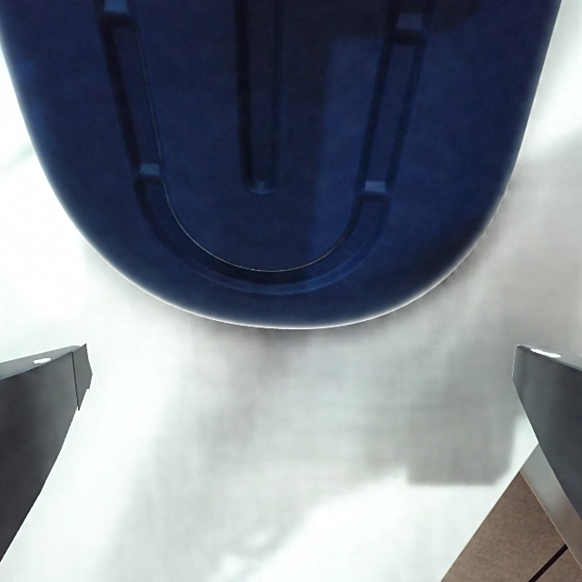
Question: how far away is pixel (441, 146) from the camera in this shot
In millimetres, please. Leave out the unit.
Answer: 96

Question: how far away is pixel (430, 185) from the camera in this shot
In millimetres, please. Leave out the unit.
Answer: 100

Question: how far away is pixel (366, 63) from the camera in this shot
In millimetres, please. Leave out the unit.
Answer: 89

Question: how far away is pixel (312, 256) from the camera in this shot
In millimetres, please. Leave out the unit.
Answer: 113

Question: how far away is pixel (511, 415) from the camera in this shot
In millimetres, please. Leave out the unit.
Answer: 159

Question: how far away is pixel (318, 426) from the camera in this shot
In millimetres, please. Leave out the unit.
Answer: 160

